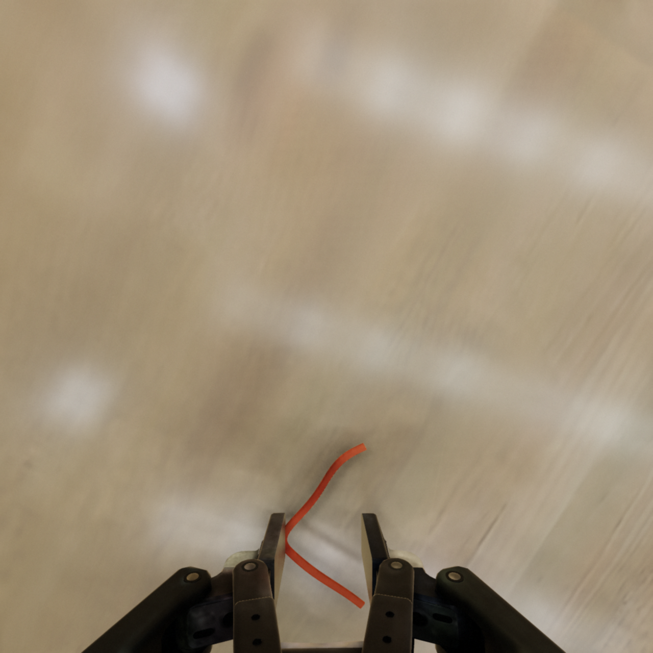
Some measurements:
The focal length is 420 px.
Q1. I'd like the distance from the camera to the small red string located at <321, 577>. Round it.
A1. About 7 inches.

Q2. what is distance of the spot at <295, 440> to the camera
Round it.
A2. About 8 inches.

Q3. If I'm looking through this camera, how far away is the spot at <337, 67>? Round it.
A3. About 7 inches.

Q4. Depth of the spot at <386, 224> from the viewer? Round it.
A4. About 8 inches.

Q5. please estimate depth for the spot at <94, 606>
Round it.
A5. About 8 inches.

Q6. Which is closer: the spot at <290, 236>, the spot at <231, 638>?
A6. The spot at <231, 638>.

Q7. From where this photo was taken, how far away is the spot at <71, 23>? Round it.
A7. About 7 inches.

